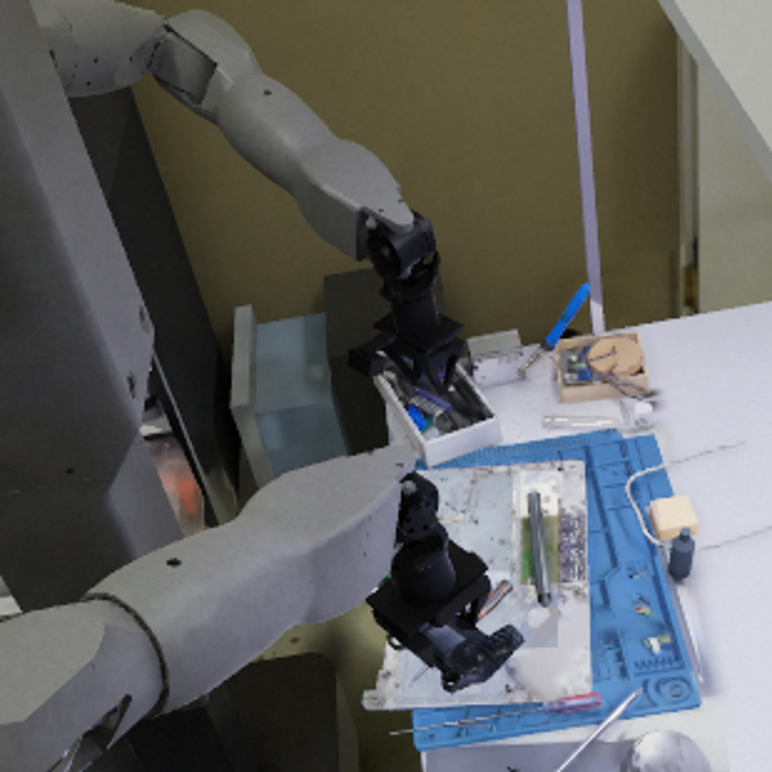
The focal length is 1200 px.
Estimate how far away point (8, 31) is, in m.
1.027
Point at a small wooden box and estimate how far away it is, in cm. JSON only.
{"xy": [591, 374], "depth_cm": 160.0}
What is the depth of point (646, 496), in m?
1.463
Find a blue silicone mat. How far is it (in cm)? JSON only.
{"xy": [616, 631], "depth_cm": 132.0}
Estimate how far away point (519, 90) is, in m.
2.420
